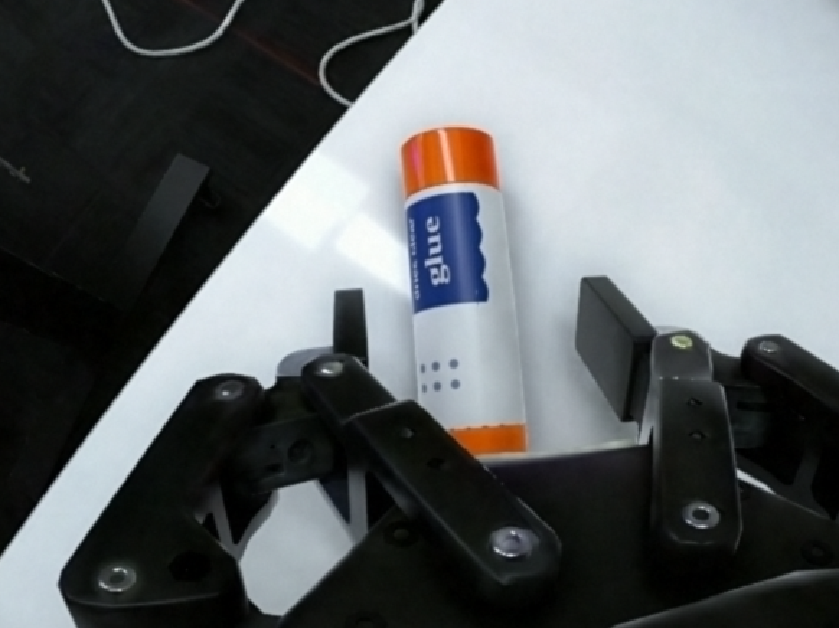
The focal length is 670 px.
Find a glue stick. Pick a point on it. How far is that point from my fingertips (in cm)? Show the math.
Where the fingertips would meet: at (470, 310), depth ≈ 17.4 cm
Glue stick: at (473, 380), depth ≈ 15.8 cm
Forward = object depth - fingertip depth = 15.8 - 17.4 = -1.6 cm
Right of the fingertips ≈ -0.2 cm
Down from the fingertips ≈ 1.6 cm
Total distance = √(forward² + right² + down²) = √((-1.6)² + (-0.2)² + 1.6²) = 2.3 cm
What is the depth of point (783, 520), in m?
0.078
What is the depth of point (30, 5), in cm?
126.1
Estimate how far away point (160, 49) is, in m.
1.212
